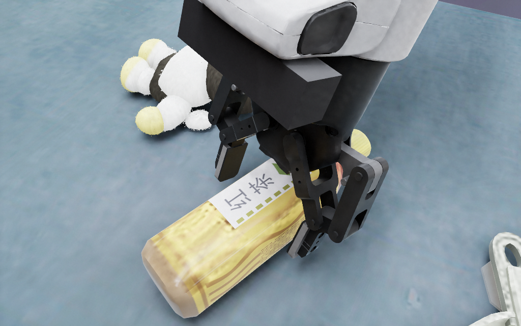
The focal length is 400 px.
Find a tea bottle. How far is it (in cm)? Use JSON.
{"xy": [254, 233], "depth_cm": 29.2}
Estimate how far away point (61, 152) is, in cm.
40.9
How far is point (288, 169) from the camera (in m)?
0.283
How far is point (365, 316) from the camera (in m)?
0.311
